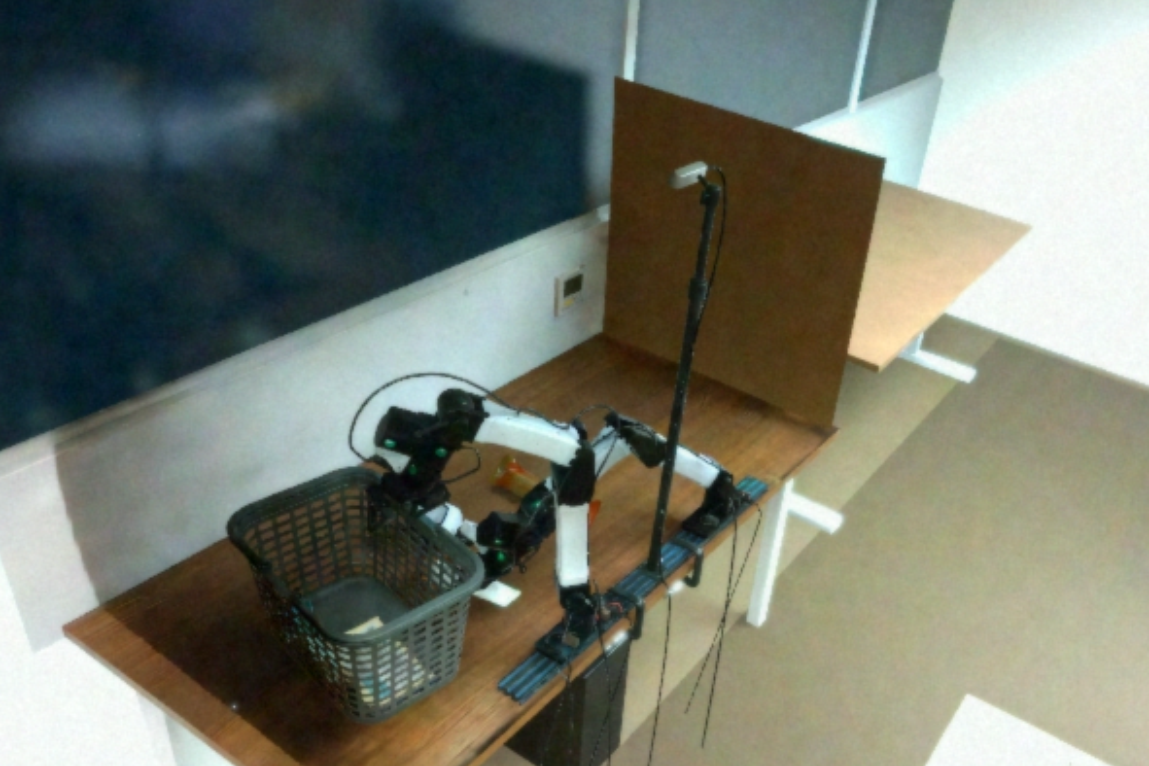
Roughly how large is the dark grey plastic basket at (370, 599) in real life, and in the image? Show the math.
Actual size ≈ 47.1 cm
Opposite edges: (282, 491), (450, 680)
Apparent size = √((450 − 282)² + (680 − 491)²) = 253 px
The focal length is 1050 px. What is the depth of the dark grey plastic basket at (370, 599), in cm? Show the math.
Depth = focal length × actual size / apparent size = 1050 × 47.1 / 253 = 195.5 cm
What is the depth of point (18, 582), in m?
1.871
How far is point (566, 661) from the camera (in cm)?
204.0
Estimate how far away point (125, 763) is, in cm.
225.3
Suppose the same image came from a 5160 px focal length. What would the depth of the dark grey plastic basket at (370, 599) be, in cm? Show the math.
Depth = focal length × actual size / apparent size = 5160 × 47.1 / 253 = 960.6 cm
